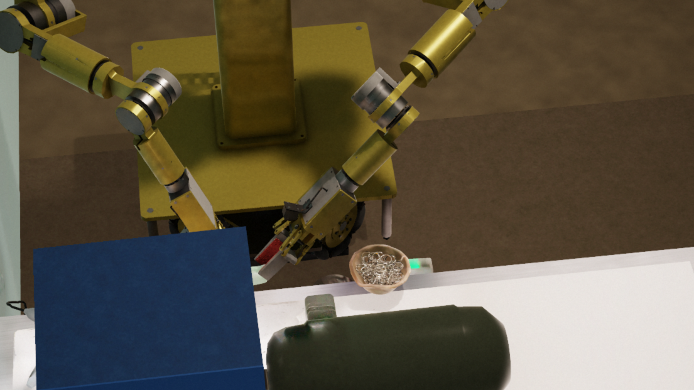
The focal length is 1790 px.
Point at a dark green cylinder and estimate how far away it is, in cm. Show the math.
Position in the image: (349, 350)
Edge pixels: (268, 379), (509, 352)
Size in pixels = √((509 - 268)² + (379 - 352)²) = 243 px
Real size ≈ 38.7 cm
Depth = focal length × real size / size in pixels = 1790 × 38.7 / 243 = 285.1 cm
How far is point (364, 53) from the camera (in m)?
3.735
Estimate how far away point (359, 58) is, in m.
3.726
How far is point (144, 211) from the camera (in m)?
3.477
